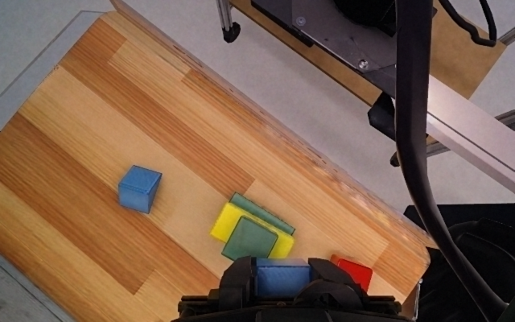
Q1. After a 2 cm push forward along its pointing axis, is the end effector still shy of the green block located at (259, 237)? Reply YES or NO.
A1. YES

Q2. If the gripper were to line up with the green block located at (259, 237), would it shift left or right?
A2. Left, no doubt.

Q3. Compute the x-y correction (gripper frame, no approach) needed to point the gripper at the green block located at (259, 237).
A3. The gripper should go 1.3 cm to the left and 1.5 cm up.

